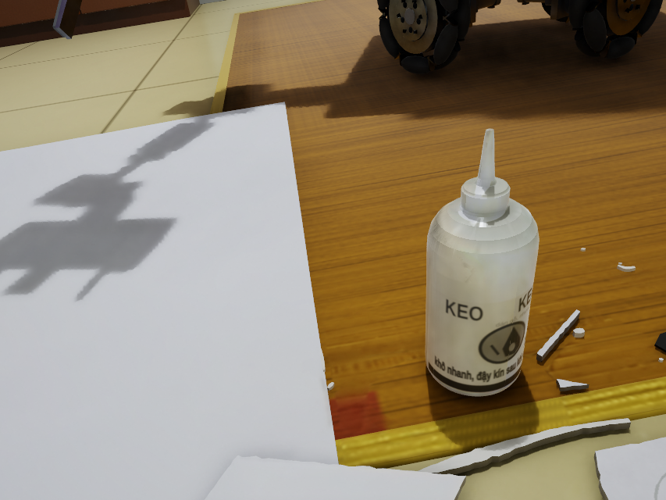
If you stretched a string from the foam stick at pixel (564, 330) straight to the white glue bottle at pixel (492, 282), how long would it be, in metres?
0.099 m.

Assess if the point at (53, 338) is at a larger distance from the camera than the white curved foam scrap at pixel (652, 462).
Yes.

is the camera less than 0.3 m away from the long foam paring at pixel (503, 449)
Yes.

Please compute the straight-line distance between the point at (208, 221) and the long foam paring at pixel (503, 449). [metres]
0.331 m.

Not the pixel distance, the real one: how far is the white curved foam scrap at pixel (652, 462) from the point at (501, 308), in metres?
0.093 m.

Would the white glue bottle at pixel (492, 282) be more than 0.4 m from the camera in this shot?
No.

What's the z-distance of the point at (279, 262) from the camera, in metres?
0.407 m.

